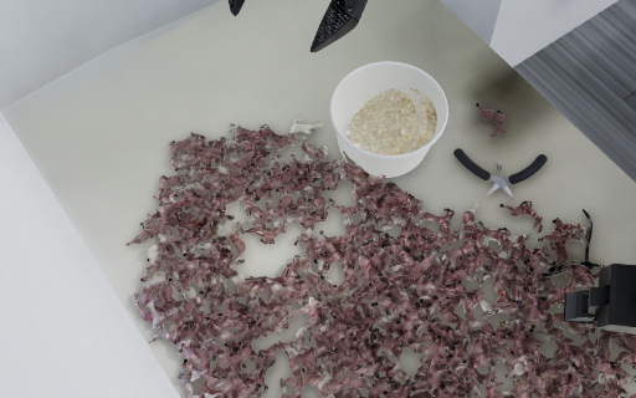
the translucent plastic tub located at x=414, y=77 depth from viewpoint: 38 in
lens-to-point x=375, y=138 distance: 37 in
est. distance the animal figurine located at x=560, y=245 to the black handled pliers located at x=540, y=162: 5 in
the animal figurine located at x=560, y=245 depth estimate: 35 in
measured depth of the black handled pliers located at x=540, y=162: 37 in
point x=155, y=263 distance from viewpoint: 36 in
depth at point x=343, y=269: 35 in
